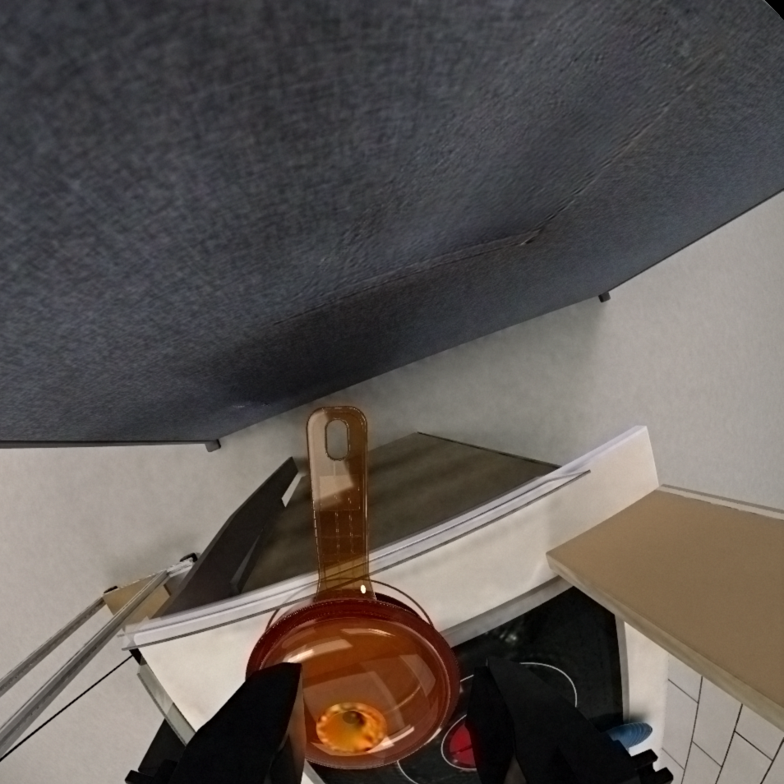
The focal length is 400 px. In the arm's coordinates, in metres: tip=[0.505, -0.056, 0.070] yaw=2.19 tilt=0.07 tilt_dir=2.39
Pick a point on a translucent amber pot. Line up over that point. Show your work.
Translucent amber pot: at (344, 528)
Going straight down, the gripper lands at: (370, 606)
Gap right in the picture ≈ -0.009 m
Gap up in the picture ≈ 0.029 m
Picture right, in the arm's axes = (cos(yaw), sin(yaw)) = (cos(2.19), sin(2.19)) = (-0.580, 0.814)
Picture up, in the arm's axes = (-sin(yaw), cos(yaw)) = (-0.814, -0.580)
Move = gap right × picture right + gap up × picture up = -0.009 × (-0.580, 0.814) + 0.029 × (-0.814, -0.580) = (-0.018, -0.024) m
New position = tip + move = (0.505, -0.056) + (-0.018, -0.024) = (0.487, -0.080) m
Distance to move = √((-0.018)² + (-0.024)²) = 0.030 m
Lined up before the move (within 0.02 m)? 0.030 ≥ 0.02, so no
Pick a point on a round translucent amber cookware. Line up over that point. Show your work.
Round translucent amber cookware: at (388, 650)
Going straight down, the gripper lands at: (370, 606)
Gap right in the picture ≈ 0.005 m
Gap up in the picture ≈ -0.011 m
Picture right, in the arm's axes = (cos(yaw), sin(yaw)) = (cos(2.19), sin(2.19)) = (-0.580, 0.814)
Picture up, in the arm's axes = (-sin(yaw), cos(yaw)) = (-0.814, -0.580)
Move = gap right × picture right + gap up × picture up = 0.005 × (-0.580, 0.814) + (-0.011) × (-0.814, -0.580) = (0.006, 0.010) m
New position = tip + move = (0.505, -0.056) + (0.006, 0.010) = (0.511, -0.046) m
Distance to move = √(0.006² + 0.010²) = 0.012 m
Lined up before the move (within 0.02 m)? 0.012 < 0.02, so yes
